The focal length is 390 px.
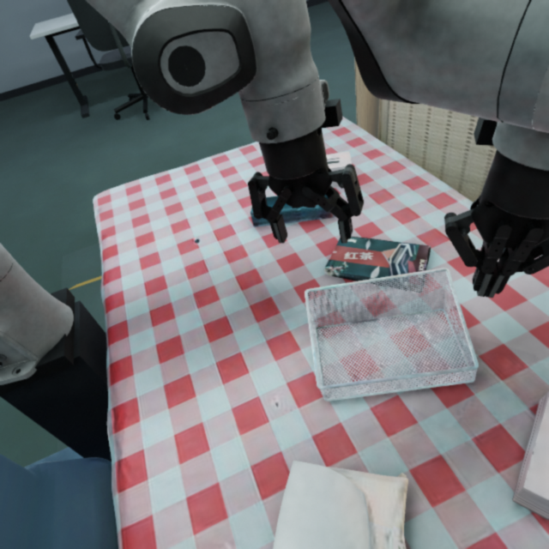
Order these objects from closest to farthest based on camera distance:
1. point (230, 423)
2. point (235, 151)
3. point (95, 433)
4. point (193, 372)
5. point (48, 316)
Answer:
point (230, 423), point (193, 372), point (48, 316), point (95, 433), point (235, 151)

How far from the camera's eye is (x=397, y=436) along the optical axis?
0.46 metres

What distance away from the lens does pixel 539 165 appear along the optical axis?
297mm

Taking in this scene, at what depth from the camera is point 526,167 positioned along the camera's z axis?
310 mm

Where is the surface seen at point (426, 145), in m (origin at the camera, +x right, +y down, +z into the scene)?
(0.397, -0.337, 1.010)

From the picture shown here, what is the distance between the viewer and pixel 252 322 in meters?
0.62

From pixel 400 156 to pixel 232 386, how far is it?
65.6 cm

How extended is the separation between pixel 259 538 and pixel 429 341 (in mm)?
322

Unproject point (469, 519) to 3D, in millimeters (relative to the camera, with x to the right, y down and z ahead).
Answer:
(195, 245, 388)

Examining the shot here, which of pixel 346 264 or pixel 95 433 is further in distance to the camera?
pixel 95 433

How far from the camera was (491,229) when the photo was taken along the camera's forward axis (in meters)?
0.38

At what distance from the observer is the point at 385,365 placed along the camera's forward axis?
0.52 meters

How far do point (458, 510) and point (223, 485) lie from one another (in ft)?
0.83

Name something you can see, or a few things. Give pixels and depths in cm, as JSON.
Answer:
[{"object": "white wire mesh basket", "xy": [408, 377], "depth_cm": 46.7}]

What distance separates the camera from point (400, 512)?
1.215ft

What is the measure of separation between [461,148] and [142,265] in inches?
30.06

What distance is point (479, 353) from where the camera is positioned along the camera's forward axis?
512mm

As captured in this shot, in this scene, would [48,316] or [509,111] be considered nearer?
[509,111]
